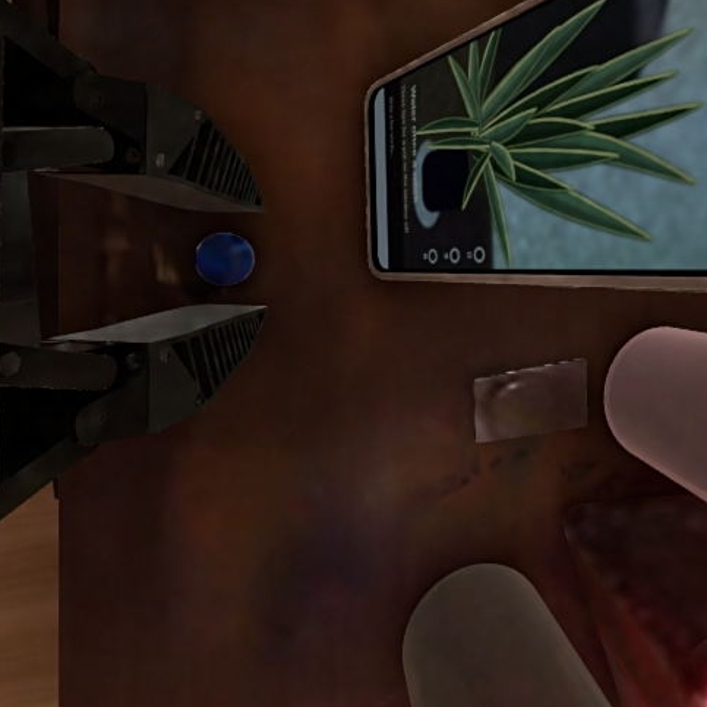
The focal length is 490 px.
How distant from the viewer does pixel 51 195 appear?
22.1 centimetres

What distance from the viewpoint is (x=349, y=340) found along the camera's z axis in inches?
8.25

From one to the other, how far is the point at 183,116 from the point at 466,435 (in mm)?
163

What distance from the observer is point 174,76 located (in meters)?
0.19

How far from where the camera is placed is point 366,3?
0.596 feet

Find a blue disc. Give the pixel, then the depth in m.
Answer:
(212, 258), 0.192 m

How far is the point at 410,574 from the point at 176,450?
110 mm

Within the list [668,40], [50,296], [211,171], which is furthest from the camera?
[50,296]

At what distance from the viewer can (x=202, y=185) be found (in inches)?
5.71

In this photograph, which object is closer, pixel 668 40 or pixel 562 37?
pixel 668 40

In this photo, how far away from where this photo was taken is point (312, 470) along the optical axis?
8.64 inches

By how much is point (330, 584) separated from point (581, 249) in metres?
0.18

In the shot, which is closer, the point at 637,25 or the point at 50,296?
the point at 637,25

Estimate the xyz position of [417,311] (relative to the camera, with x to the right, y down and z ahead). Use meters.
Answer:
(0.031, -0.022, 0.208)

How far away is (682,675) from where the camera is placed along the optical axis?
12.5cm

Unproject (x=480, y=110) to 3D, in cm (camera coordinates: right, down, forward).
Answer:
(3.9, -7.5, 13.1)

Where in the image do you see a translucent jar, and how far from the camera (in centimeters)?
[685,384], 16.5 centimeters

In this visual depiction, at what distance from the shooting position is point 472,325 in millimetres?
211

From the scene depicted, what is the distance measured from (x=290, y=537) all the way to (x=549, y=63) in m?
0.20
